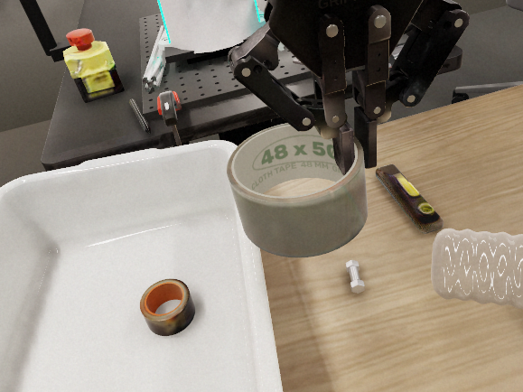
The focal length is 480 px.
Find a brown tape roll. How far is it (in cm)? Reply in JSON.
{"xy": [165, 328], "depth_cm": 43.2}
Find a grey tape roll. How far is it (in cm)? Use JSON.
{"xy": [287, 153], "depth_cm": 35.0}
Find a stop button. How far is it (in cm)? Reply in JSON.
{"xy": [90, 70], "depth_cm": 74.1}
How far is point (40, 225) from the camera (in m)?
0.542
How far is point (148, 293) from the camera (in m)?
0.453
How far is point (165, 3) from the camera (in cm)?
73.2
